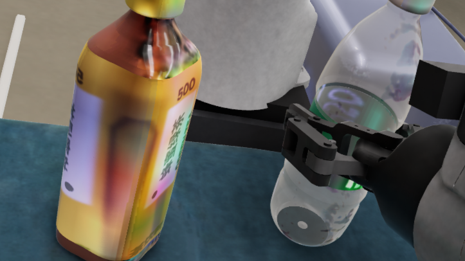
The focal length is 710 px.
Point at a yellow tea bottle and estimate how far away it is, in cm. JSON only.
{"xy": [113, 222], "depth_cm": 43.9}
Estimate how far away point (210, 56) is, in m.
0.630
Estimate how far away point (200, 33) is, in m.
0.627
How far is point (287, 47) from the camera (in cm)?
65.7
